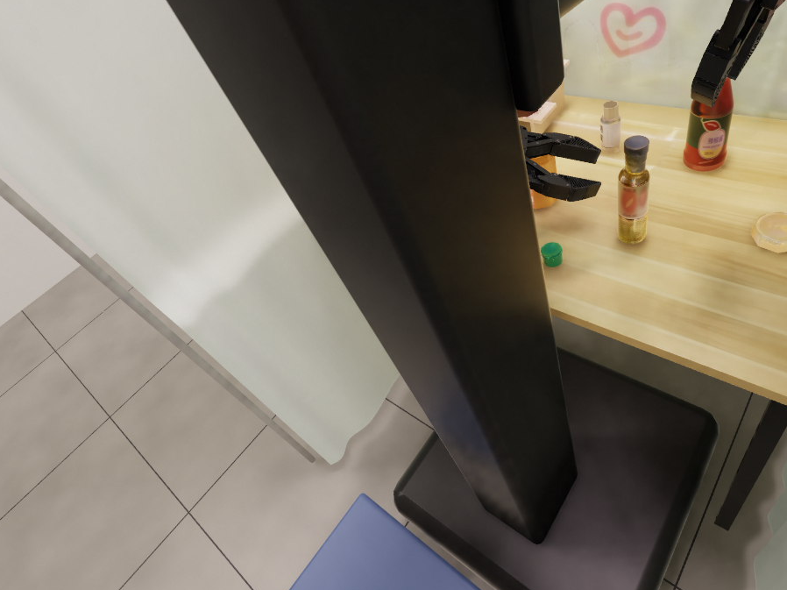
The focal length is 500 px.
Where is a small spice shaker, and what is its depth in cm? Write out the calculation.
Location: (612, 145)
Endpoints: (610, 100), (610, 153)
Size in the image = 153 - 100 = 53 px
Actual size: about 9.8 cm
Distance from the camera = focal length * actual size / size in the image = 500 * 9.8 / 53 = 92.5 cm
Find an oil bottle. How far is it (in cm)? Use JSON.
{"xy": [633, 214], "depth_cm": 75.4}
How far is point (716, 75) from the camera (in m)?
0.523
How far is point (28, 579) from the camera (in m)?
1.483
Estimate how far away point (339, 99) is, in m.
0.294
